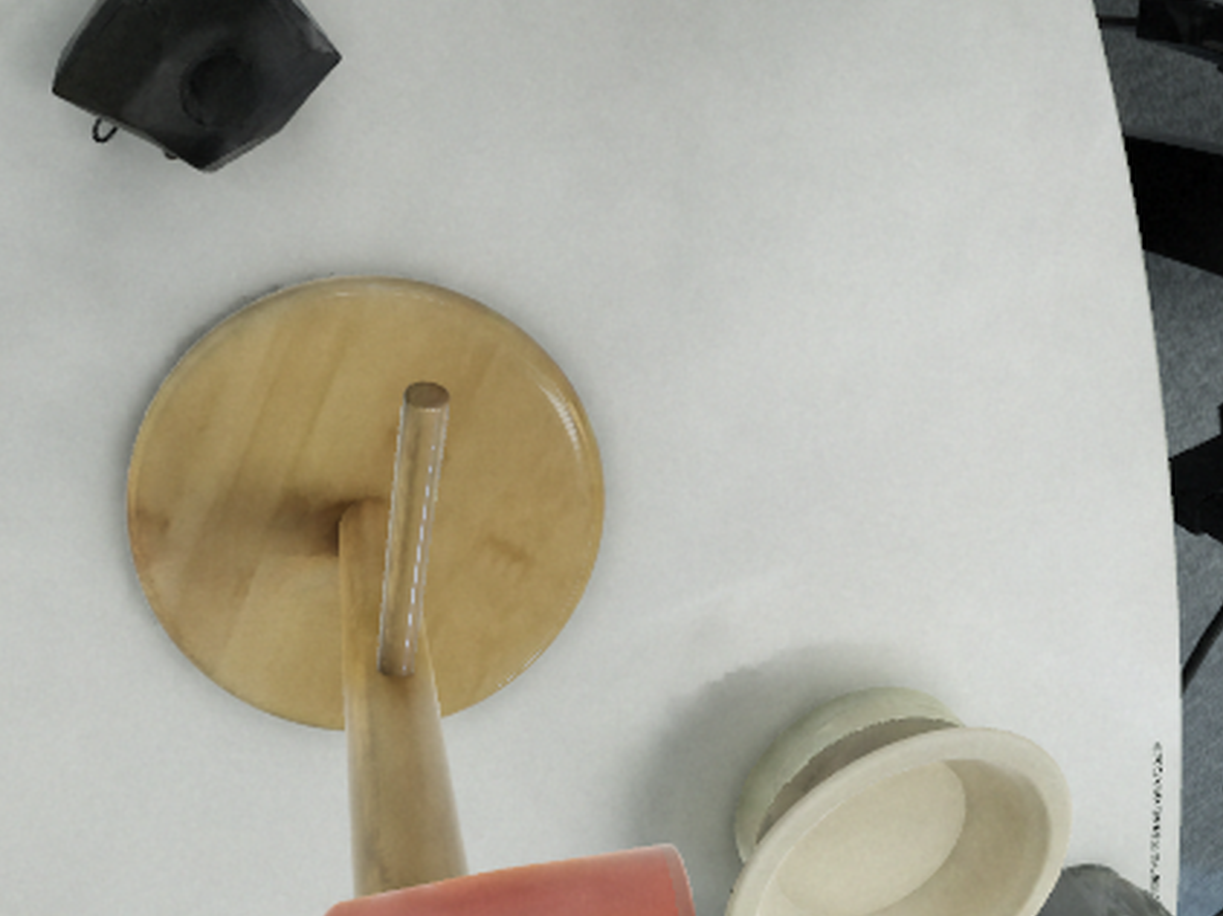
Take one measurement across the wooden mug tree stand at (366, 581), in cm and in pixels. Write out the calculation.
True span: about 15.9 cm
Endpoints: (220, 686), (591, 421)
Span in the image = sqrt((591 - 220)^2 + (686 - 421)^2) = 456 px
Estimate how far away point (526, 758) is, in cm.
43.4
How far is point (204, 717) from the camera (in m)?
0.400
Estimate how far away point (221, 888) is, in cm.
43.5
